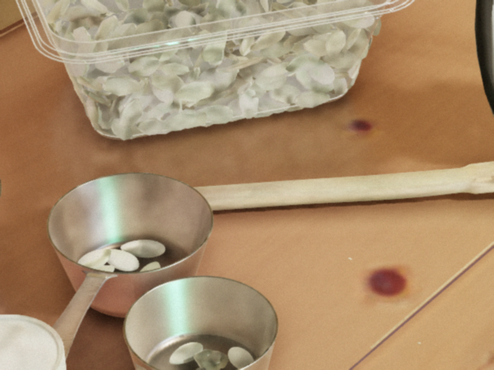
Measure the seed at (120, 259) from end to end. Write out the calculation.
Actual span ≈ 1.3 cm
Endpoints: (109, 257), (138, 263)
Span in pixels = sqrt((138 - 109)^2 + (263 - 257)^2) = 30 px
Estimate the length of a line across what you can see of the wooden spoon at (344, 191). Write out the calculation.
Actual span ≈ 1.1 cm
Endpoints: (343, 177), (345, 201)
Span in pixels = sqrt((345 - 343)^2 + (201 - 177)^2) = 24 px
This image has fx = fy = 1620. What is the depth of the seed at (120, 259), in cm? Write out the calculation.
Distance = focal length * actual span / span in pixels = 1620 * 1.3 / 30 = 70.2 cm
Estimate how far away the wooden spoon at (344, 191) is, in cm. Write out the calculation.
Distance = focal length * actual span / span in pixels = 1620 * 1.1 / 24 = 74.3 cm
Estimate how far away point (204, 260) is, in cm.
72.0
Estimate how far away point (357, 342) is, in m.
0.68
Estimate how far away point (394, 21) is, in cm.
88.7
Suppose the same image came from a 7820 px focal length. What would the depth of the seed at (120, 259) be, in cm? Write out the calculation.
Distance = focal length * actual span / span in pixels = 7820 * 1.3 / 30 = 338.9 cm
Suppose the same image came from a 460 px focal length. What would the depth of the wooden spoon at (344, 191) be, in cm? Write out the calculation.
Distance = focal length * actual span / span in pixels = 460 * 1.1 / 24 = 21.1 cm
